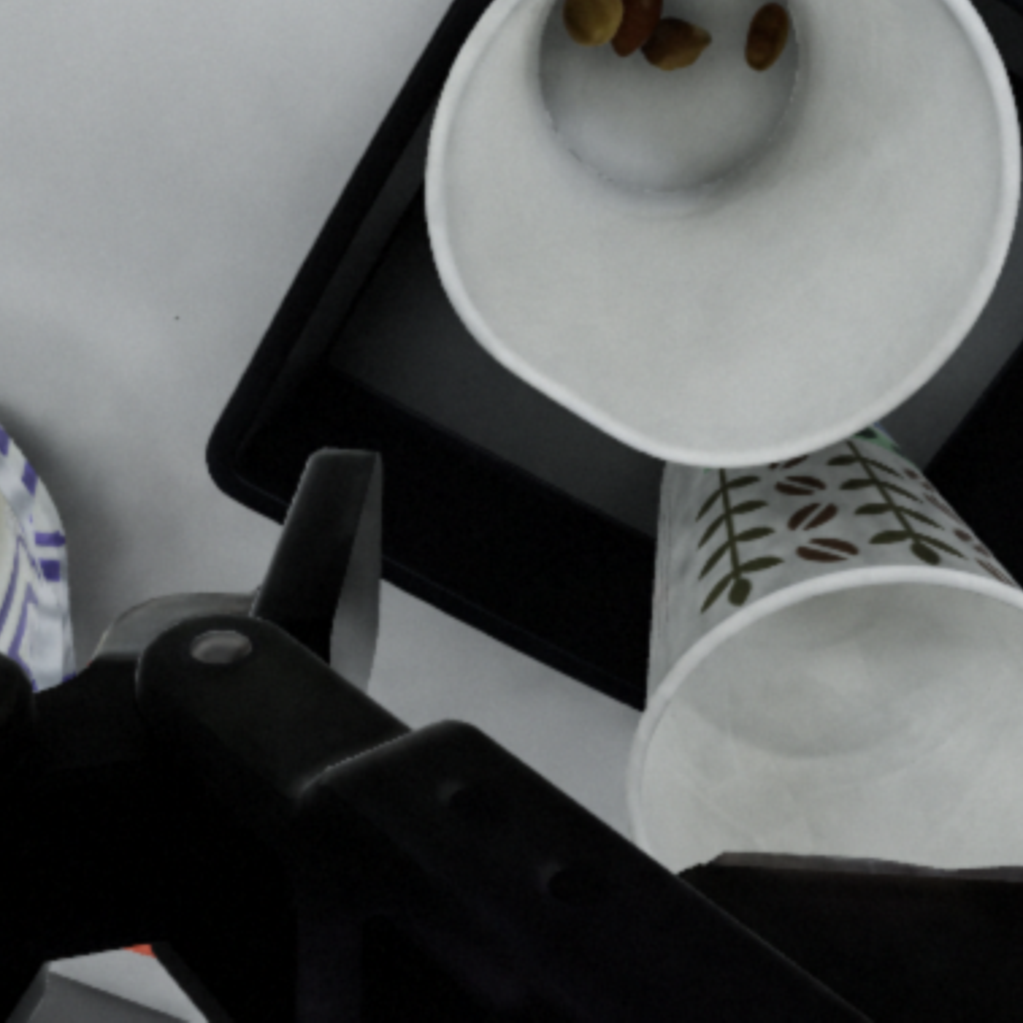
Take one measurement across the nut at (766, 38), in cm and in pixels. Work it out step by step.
Real size: about 1.5 cm
Edges: (760, 72), (773, 2)
Size in pixels = sqrt((773 - 760)^2 + (72 - 2)^2) = 71 px
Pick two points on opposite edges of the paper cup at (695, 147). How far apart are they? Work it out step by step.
Real size: about 8.9 cm
Edges: (484, 12), (973, 324)
Size in pixels = sqrt((973 - 484)^2 + (324 - 12)^2) = 580 px
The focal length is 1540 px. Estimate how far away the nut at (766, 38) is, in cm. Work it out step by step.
Depth = focal length * real size / size in pixels = 1540 * 1.5 / 71 = 32.5 cm
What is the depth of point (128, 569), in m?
0.39
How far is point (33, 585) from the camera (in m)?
0.36
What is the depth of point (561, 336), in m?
0.26
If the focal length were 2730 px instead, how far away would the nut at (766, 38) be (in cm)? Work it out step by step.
Depth = focal length * real size / size in pixels = 2730 * 1.5 / 71 = 57.7 cm
